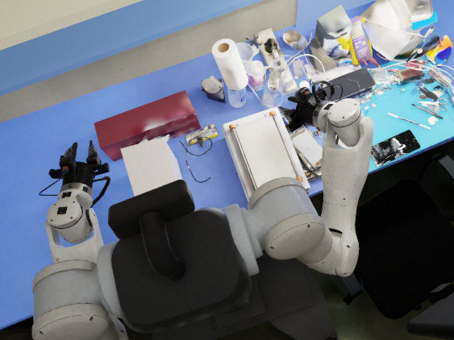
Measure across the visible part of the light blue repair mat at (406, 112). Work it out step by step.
Real span ≈ 25.4 cm
Edge pixels: (394, 84), (422, 149)
Apparent span = √((422 - 394)² + (149 - 84)²) = 71 px
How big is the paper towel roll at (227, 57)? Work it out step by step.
Real span ≈ 16.1 cm
Edge pixels: (220, 39), (240, 90)
Apparent span = √((240 - 220)² + (90 - 39)²) = 55 px
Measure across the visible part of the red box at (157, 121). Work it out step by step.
Real span ≈ 30.2 cm
Edge pixels: (99, 144), (193, 108)
Apparent span = √((193 - 99)² + (144 - 108)²) = 101 px
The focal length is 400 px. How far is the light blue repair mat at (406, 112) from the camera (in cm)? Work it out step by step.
Distance = focal length × real span / apparent span = 400 × 25.4 / 71 = 143.1 cm
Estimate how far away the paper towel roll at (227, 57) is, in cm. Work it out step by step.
Distance = focal length × real span / apparent span = 400 × 16.1 / 55 = 117.1 cm
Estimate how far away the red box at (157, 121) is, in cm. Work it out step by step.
Distance = focal length × real span / apparent span = 400 × 30.2 / 101 = 119.6 cm
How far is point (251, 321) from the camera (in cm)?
174.1
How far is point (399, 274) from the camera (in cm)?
152.4
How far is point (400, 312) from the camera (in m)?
1.482
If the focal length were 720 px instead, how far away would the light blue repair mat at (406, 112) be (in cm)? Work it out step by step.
Distance = focal length × real span / apparent span = 720 × 25.4 / 71 = 257.6 cm
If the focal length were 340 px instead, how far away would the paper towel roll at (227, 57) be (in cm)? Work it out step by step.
Distance = focal length × real span / apparent span = 340 × 16.1 / 55 = 99.5 cm
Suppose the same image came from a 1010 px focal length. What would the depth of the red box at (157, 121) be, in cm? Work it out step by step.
Distance = focal length × real span / apparent span = 1010 × 30.2 / 101 = 302.0 cm
